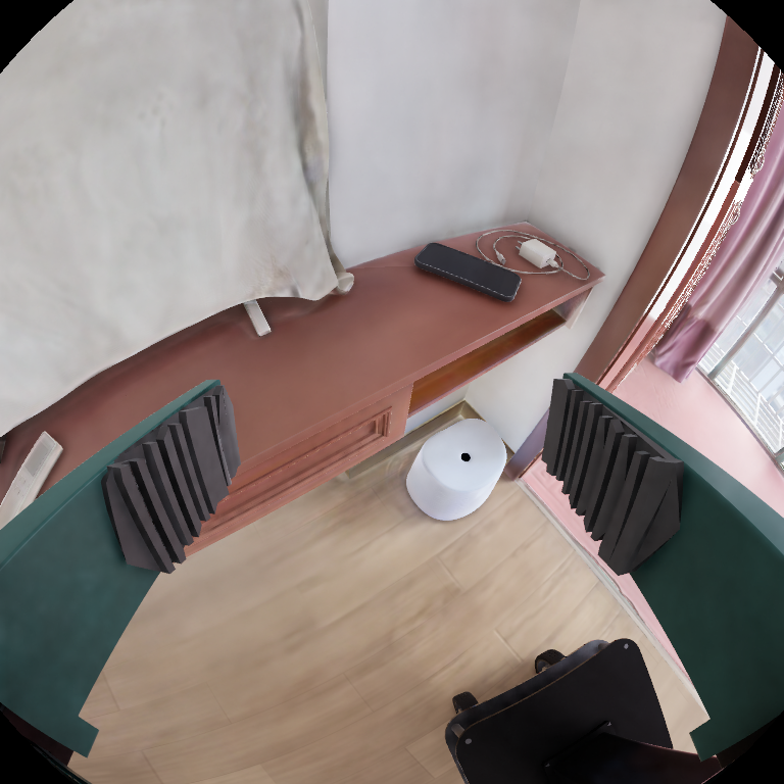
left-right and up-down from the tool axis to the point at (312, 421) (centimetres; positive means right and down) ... [-8, +11]
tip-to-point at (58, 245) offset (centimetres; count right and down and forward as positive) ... [-34, -10, +17]
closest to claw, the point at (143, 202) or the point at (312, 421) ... point at (312, 421)
